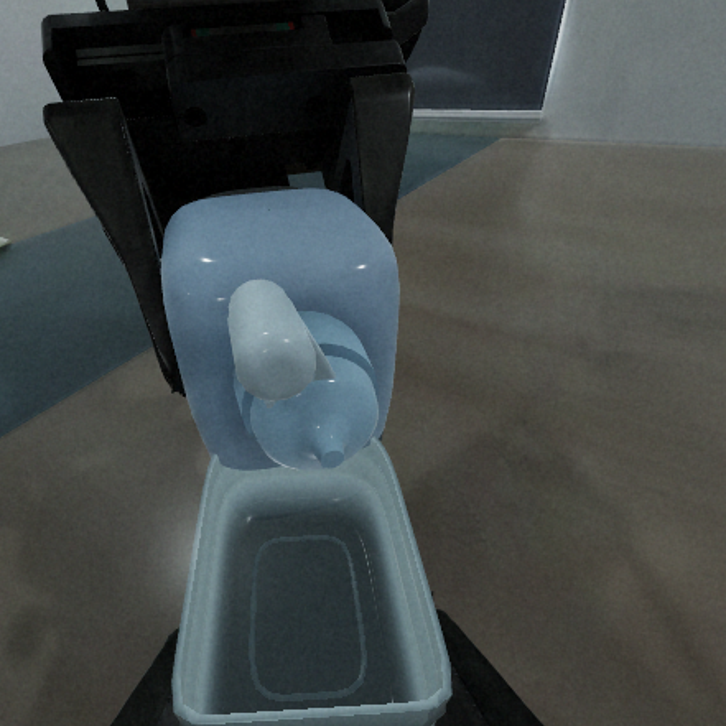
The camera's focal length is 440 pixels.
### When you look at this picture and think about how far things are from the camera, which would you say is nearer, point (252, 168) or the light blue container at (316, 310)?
light blue container at (316, 310)

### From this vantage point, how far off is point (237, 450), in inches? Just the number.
4.0

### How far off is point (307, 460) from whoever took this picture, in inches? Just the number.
3.3

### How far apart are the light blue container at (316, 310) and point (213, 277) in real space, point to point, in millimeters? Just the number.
22

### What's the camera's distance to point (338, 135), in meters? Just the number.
0.144

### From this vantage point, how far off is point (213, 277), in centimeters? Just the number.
8.5

